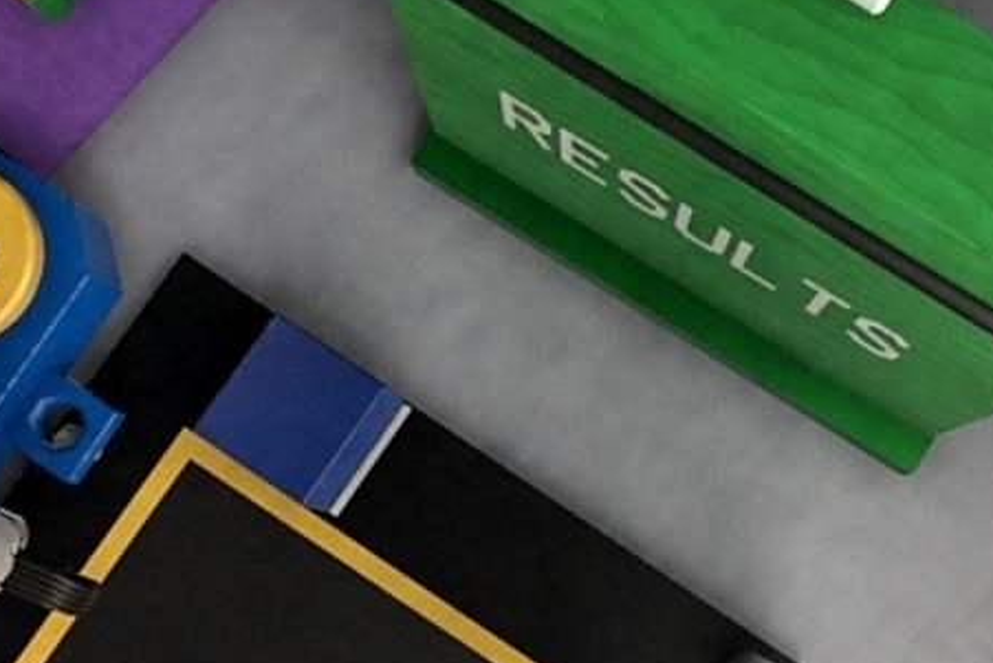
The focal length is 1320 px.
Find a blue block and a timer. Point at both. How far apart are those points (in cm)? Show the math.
Blue block: at (276, 426), depth ≈ 27.1 cm
Timer: at (27, 287), depth ≈ 26.5 cm
Offset across the image ≈ 5.6 cm
Depth offset = 27.1 − 26.5 = 0.6 cm
Straight-line distance = √(offset across the image² + depth offset²) = √(5.6² + 0.6²) = 5.6 cm
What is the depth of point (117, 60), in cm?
30.4
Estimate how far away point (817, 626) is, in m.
0.31
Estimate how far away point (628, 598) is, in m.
0.30
